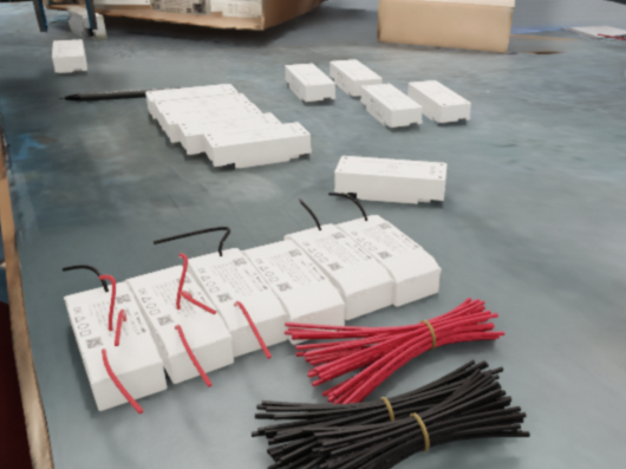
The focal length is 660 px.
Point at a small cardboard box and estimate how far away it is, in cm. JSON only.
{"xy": [438, 20], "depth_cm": 104.9}
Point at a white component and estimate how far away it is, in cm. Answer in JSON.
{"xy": [64, 58], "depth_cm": 84.4}
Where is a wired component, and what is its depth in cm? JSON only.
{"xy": [119, 360], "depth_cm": 34.3}
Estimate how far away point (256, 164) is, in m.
0.626
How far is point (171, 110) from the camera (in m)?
0.681
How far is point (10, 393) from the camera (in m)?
0.916
